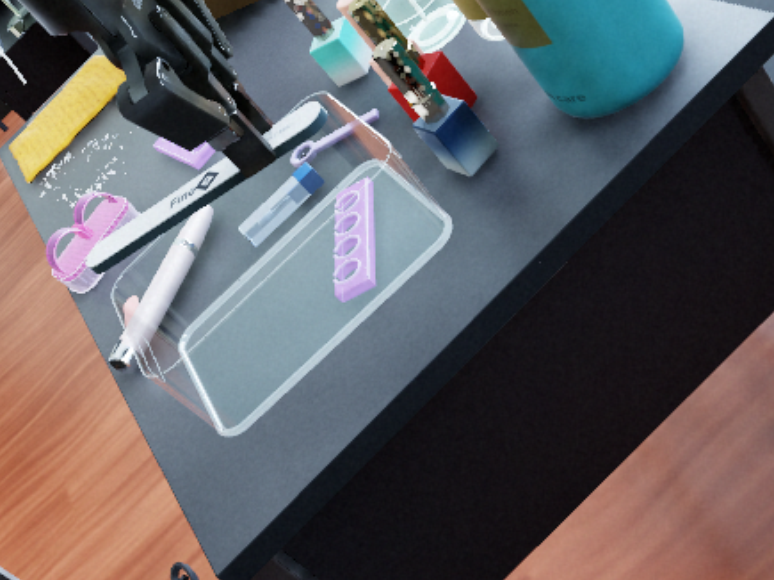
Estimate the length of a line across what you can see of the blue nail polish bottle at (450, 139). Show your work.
Physical span ≈ 3.4 cm
Endpoints: (434, 154), (478, 117)
Apparent span = sqrt((478 - 434)^2 + (154 - 117)^2) = 57 px
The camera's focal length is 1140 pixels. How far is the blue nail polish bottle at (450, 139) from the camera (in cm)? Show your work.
Distance from the camera = focal length * physical span / apparent span = 1140 * 3.4 / 57 = 68.0 cm
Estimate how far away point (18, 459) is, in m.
2.39
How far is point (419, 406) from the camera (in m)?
0.58
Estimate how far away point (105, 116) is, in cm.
112.1
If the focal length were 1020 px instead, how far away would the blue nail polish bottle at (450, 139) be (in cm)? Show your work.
Distance from the camera = focal length * physical span / apparent span = 1020 * 3.4 / 57 = 60.8 cm
